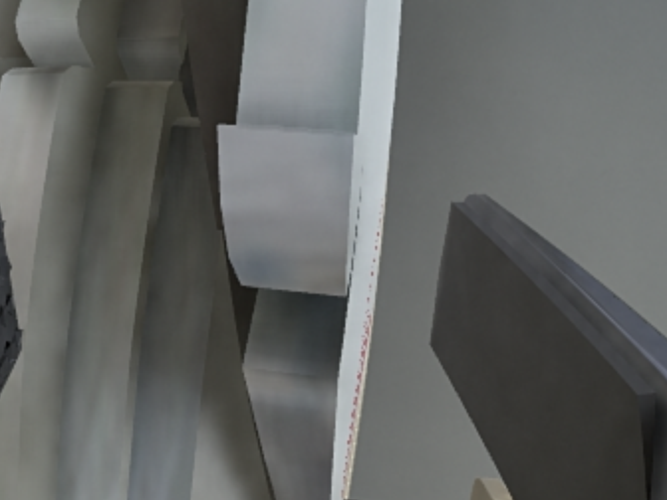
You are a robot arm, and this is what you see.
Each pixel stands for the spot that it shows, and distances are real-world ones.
From point column 306, row 6 to point column 62, row 399 it is 10.0 cm.
Of point column 306, row 6 and point column 46, row 54, the one in front from the camera's view is point column 306, row 6.
The nearer to the camera, of point column 276, row 213 and point column 157, row 215, is point column 276, row 213.
From the lens, point column 261, row 274 is about 8.9 cm away.
From where the picture was taken, point column 294, row 425 is about 12.0 cm away.
Looking through the camera, point column 62, row 399 is about 12.9 cm away.
